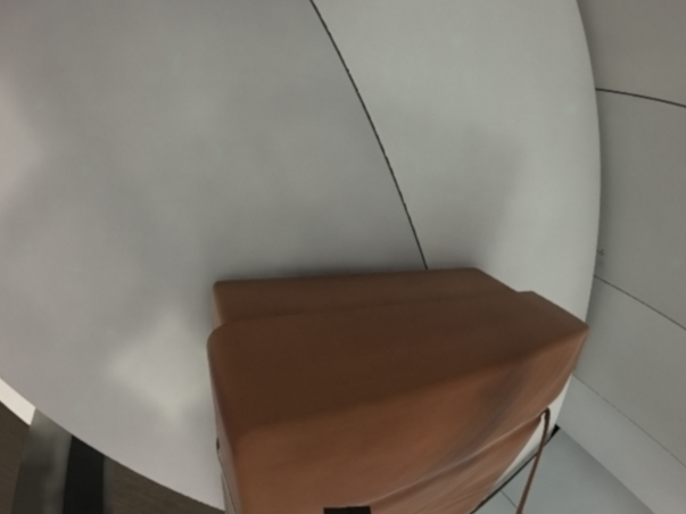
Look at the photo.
<question>how far should the hand go to the side and up or down to be in front of the spot at [66, 75]
Answer in a sentence.</question>
<answer>To line the gripper up with the spot at [66, 75], it should move 0.165 m to the left and 0.196 m up.</answer>
<question>Is the brown box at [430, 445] less than 0.1 m from the gripper's fingertips? (Y/N)</question>
<answer>Y.</answer>
<question>The spot at [148, 391] sits on which side of the fingers, left or right? Answer in a sentence.</question>
<answer>The side of the gripper that the spot at [148, 391] is on is the left.</answer>
<question>What's the lateral misalignment of the spot at [320, 471] relative to the jaws? Answer in a sentence.</question>
<answer>The TCP must translate sideways to align with the spot at [320, 471], by 0.009 m to the left.</answer>
<question>What is the depth gap between the gripper fingertips and the spot at [320, 471], along the approach direction only? Answer in a sentence.</question>
<answer>Along the gripper's pointing direction, the spot at [320, 471] lies ahead of the fingertips by 0.028 m.</answer>
